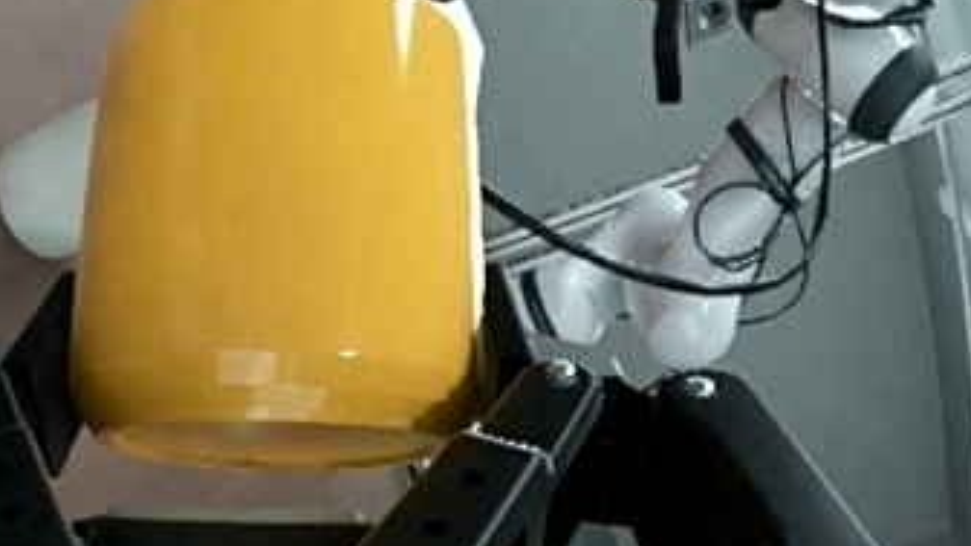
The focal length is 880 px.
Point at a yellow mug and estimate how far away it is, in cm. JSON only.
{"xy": [252, 316], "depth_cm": 11.4}
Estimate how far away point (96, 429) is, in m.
0.126
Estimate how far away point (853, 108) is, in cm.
68.1
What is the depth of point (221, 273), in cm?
11.7
